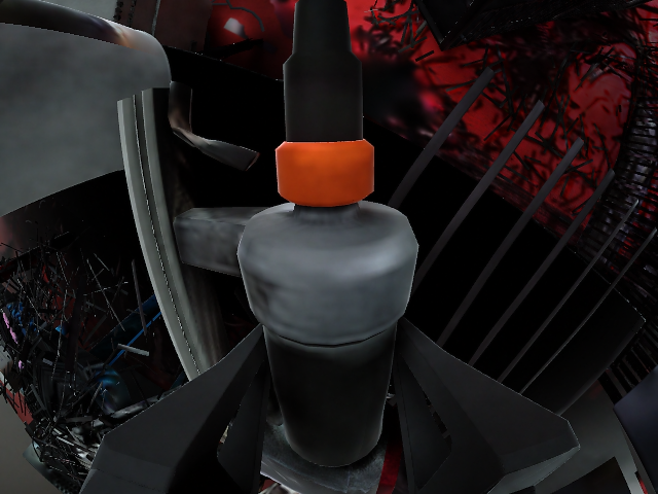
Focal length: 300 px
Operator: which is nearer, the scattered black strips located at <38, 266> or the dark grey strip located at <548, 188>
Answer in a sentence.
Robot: Of the scattered black strips located at <38, 266> and the dark grey strip located at <548, 188>, the one in front from the camera's view is the dark grey strip.
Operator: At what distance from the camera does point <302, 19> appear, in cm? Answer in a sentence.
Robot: Looking through the camera, point <302, 19> is about 6.0 cm away.
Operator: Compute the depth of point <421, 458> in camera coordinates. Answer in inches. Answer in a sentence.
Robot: The z-distance from the camera to point <421, 458> is 3.0 in.
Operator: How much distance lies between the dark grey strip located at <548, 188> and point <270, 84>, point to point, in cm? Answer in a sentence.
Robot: The distance of the dark grey strip located at <548, 188> from point <270, 84> is about 19.9 cm.
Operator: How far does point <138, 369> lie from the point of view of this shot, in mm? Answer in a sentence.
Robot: Looking through the camera, point <138, 369> is about 1107 mm away.
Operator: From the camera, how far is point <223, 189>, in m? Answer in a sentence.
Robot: Point <223, 189> lies at roughly 0.203 m from the camera.
